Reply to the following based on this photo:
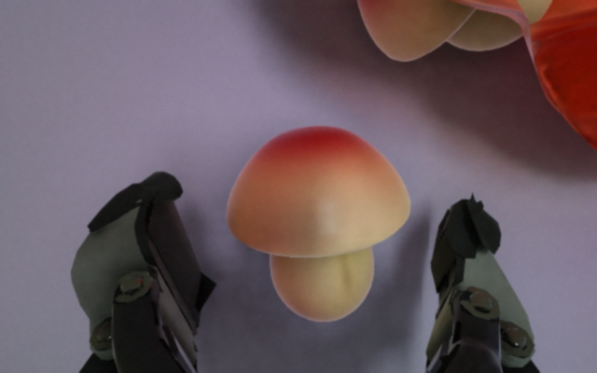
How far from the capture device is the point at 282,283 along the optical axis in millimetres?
111

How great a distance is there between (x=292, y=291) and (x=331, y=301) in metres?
0.014

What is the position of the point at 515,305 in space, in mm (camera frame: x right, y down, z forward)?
(59, 32, 83)

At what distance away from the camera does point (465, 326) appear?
0.070 m

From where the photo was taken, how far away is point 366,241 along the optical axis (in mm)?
87

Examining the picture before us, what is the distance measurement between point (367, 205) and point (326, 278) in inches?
1.27

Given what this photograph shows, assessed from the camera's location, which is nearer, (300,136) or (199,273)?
(300,136)

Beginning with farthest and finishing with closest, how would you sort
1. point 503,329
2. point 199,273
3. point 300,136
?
point 199,273 → point 300,136 → point 503,329

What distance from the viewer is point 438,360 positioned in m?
0.065

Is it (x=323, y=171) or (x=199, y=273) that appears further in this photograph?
(x=199, y=273)

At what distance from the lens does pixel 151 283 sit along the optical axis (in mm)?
74

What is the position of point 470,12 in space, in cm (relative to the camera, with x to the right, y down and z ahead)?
(5.4, -5.5, 9.6)

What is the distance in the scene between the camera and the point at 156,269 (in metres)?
0.083

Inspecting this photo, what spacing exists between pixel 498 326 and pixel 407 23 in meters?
0.095

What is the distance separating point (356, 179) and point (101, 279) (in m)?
0.074

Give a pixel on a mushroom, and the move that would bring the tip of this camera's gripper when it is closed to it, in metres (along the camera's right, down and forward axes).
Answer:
[306,197], offset (-0.004, -0.003, -0.045)

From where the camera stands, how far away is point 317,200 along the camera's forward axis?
0.281 ft

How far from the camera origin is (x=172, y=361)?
0.061 metres
